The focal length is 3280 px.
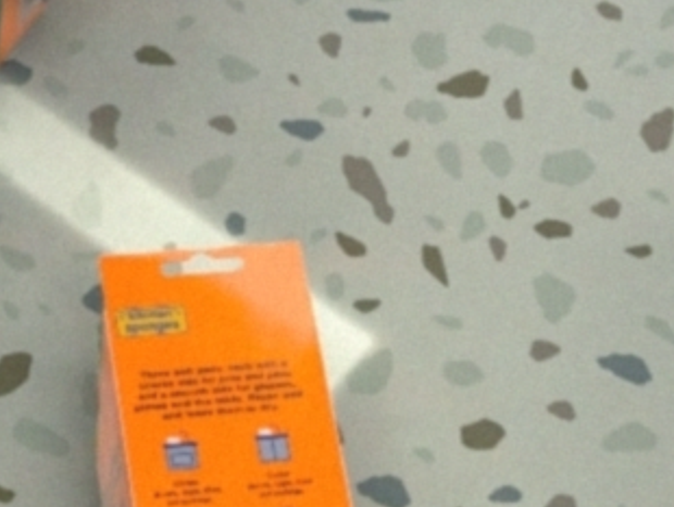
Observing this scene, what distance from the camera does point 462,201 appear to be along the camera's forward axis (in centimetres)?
120.5

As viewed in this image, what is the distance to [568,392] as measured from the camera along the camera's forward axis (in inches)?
46.02

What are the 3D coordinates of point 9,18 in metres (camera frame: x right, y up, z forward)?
(-0.118, 0.085, 1.187)

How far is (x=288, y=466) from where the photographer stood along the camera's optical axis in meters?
1.062

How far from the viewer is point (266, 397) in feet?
3.524

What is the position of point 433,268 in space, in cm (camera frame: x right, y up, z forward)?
(3.5, -0.6, 118.8)

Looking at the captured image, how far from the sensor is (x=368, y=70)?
1229 mm

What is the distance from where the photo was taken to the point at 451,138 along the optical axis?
3.998 feet

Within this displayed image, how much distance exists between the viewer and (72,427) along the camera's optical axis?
1.136 meters

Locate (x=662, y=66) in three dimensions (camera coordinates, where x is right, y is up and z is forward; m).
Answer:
(0.124, 0.071, 1.248)

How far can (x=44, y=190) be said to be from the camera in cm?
118.4

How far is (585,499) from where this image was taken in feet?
3.766
